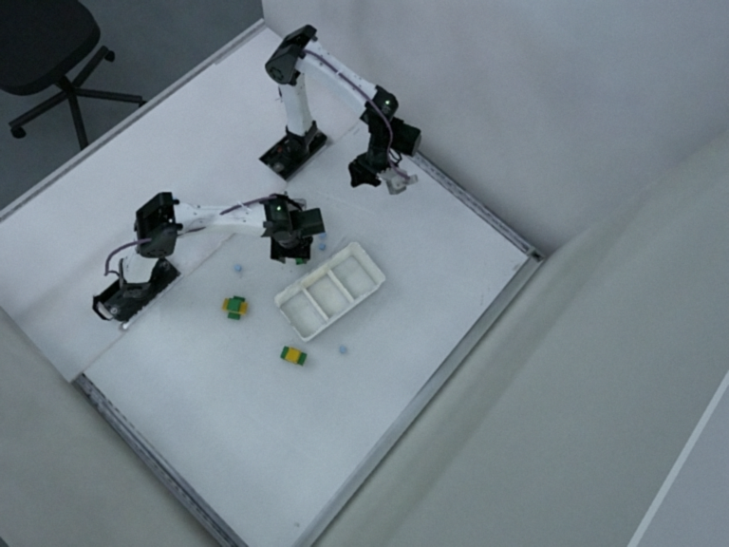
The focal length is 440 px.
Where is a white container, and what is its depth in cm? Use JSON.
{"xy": [312, 311], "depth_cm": 125.2}
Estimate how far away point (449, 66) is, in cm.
112.6
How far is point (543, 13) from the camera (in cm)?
87.3
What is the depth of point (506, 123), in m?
1.143
